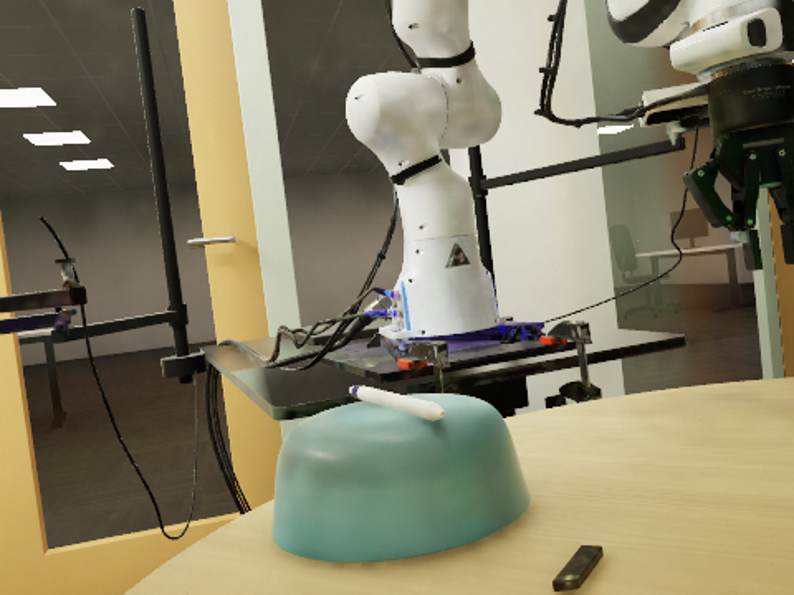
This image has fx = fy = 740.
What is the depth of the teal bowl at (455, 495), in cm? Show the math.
Physical size ≈ 15.1 cm
Edges: (274, 494), (519, 462)
Size in the image = sqrt((519 - 274)^2 + (494 - 462)^2) = 247 px
Depth = focal length * physical size / size in the image = 740 * 15.1 / 247 = 45.2 cm
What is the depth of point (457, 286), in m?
1.073
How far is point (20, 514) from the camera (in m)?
1.916
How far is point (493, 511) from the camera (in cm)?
43.3
